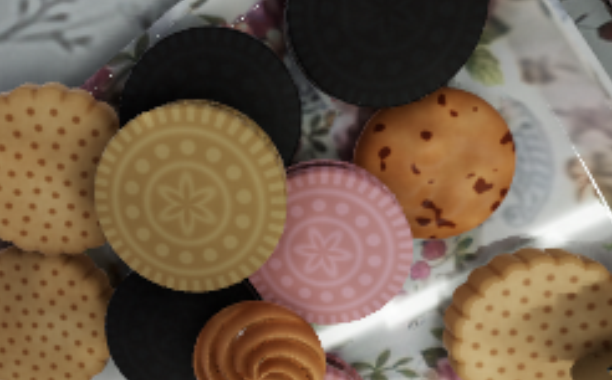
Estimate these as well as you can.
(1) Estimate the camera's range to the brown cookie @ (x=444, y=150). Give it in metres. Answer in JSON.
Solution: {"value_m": 0.134}
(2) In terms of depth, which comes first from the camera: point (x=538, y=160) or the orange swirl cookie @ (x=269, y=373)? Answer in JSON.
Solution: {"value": "orange swirl cookie @ (x=269, y=373)"}
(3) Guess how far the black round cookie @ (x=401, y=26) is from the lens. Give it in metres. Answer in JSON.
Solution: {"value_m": 0.125}
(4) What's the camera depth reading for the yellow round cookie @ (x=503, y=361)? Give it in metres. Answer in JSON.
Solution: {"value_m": 0.149}
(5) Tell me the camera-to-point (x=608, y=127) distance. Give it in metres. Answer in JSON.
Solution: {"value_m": 0.142}
